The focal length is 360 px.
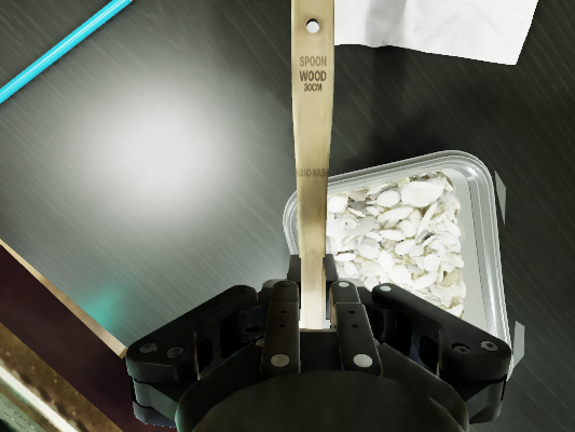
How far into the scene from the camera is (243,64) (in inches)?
10.68

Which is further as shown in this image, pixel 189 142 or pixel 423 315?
pixel 189 142

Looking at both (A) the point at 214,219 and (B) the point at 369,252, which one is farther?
(A) the point at 214,219

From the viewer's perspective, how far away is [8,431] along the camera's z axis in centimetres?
31.0

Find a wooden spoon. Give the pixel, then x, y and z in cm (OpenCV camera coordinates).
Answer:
(314, 186), at (1.4, -1.6, 18.9)

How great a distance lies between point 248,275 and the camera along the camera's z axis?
0.32 m

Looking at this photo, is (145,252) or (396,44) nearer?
(396,44)

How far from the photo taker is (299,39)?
170mm

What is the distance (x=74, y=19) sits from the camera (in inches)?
10.73

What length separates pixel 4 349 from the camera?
0.32 meters

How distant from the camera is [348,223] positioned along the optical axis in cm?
27.0

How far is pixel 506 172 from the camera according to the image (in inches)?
10.93

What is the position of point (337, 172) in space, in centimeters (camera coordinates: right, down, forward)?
(4.0, -3.5, 28.9)

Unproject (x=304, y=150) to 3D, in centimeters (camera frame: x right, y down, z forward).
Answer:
(0.9, -3.3, 18.4)

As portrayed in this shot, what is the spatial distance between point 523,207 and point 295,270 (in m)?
0.21

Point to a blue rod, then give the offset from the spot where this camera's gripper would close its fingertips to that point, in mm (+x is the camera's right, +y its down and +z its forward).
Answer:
[33, 68], offset (-205, -143, 68)

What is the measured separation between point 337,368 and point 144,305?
0.28 meters

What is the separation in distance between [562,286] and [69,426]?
0.45m

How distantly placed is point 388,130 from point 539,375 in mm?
274
